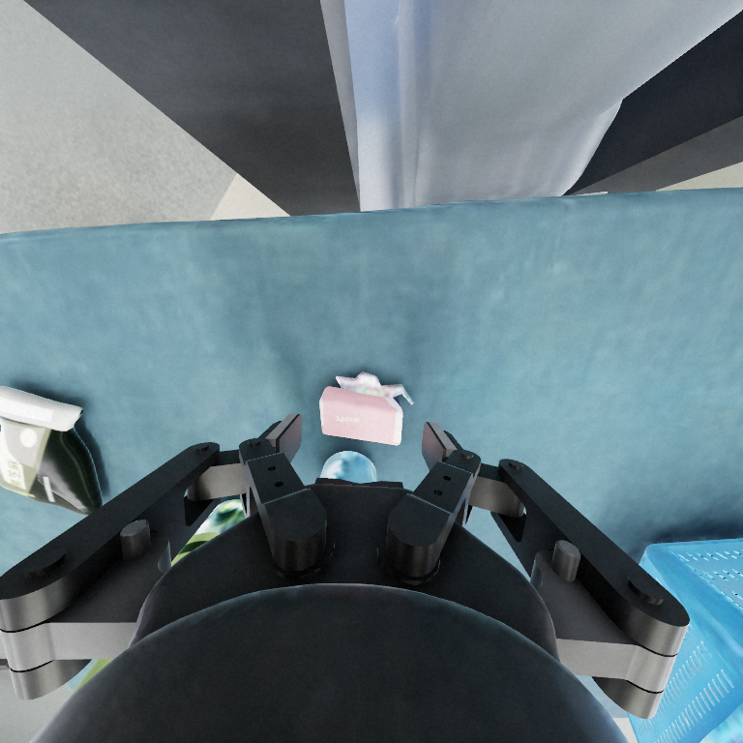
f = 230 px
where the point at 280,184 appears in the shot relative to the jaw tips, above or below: Above.
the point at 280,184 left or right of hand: Left.
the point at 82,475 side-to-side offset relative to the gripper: Left 22.3 centimeters.
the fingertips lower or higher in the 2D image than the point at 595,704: Higher.
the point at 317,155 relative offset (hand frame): Left 5.0 centimeters, up 24.9 centimeters and forward 14.7 centimeters.
